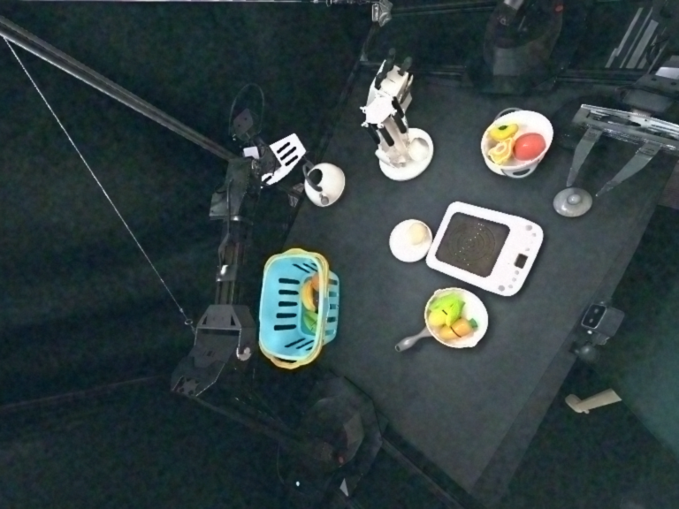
**Tell me which of the stove near (507,251) and the light blue basket near (273,273) is more distant from the lens.
(A) the stove
(B) the light blue basket**
(B)

**Need depth of the white kettle near (323,182) from the camera.
(A) 1035mm
(B) 1456mm
(C) 736mm**
(C)

**The surface at (410,410) and the gray lid near (564,201): which of them is farther from the lens?
(A) the gray lid near (564,201)
(B) the surface at (410,410)**
(B)

**Could you work out the distance between the surface at (408,170) and the stove near (507,251)?
(A) 70mm
(B) 300mm
(C) 620mm
(D) 145mm**
(B)

**Is it more than 330mm from the camera to the surface at (200,69)?
(A) No
(B) Yes**
(B)

**In terms of distance from the camera, by what margin does the surface at (236,26) exceed the surface at (173,21)?
(A) 76mm
(B) 125mm**
(A)

